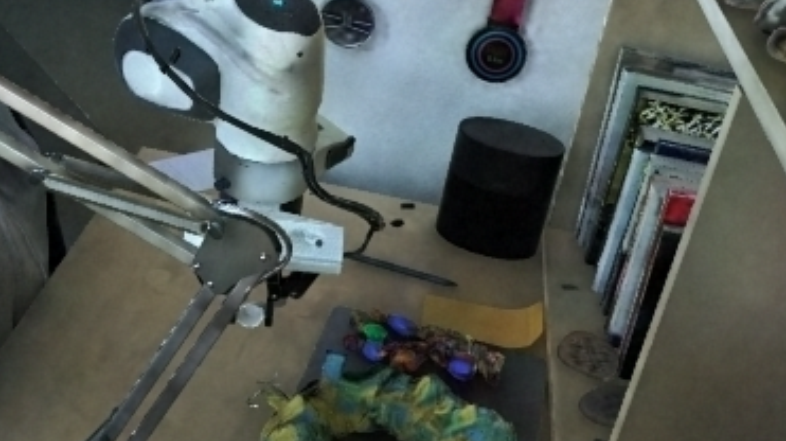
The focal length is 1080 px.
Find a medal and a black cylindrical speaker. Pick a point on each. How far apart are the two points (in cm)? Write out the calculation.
Medal: at (501, 58), depth ≈ 149.1 cm
Black cylindrical speaker: at (503, 168), depth ≈ 134.1 cm
Offset across the image ≈ 15.5 cm
Depth offset = 149.1 − 134.1 = 15.0 cm
Distance = √(offset across the image² + depth offset²) = √(15.5² + 15.0²) = 21.6 cm
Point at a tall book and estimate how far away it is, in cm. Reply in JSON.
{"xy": [662, 64], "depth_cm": 133.2}
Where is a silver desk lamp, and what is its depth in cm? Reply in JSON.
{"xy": [244, 240], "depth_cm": 61.8}
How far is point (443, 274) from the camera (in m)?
1.35
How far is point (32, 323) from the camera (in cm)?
112.3
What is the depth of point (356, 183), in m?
1.61
